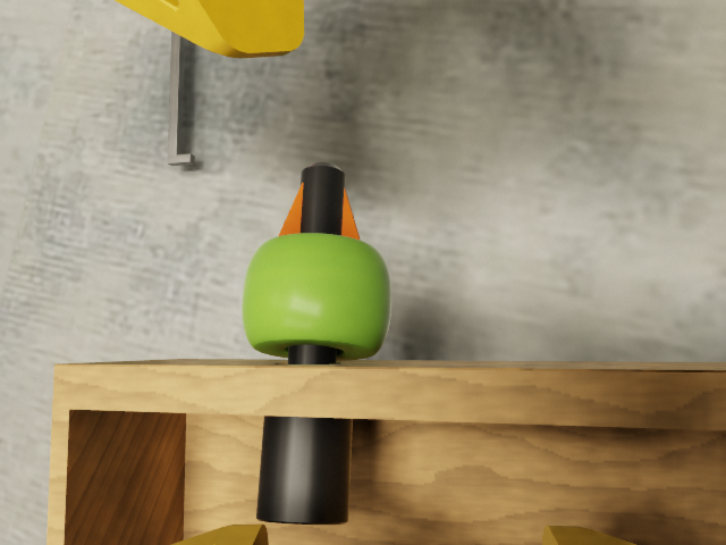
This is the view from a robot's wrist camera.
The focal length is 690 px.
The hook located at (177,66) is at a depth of 8.9 inches.
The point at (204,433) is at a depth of 6.3 inches.
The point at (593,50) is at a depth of 7.7 inches.
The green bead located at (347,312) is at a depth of 4.8 inches.
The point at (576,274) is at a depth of 7.5 inches.
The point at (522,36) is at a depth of 7.9 inches.
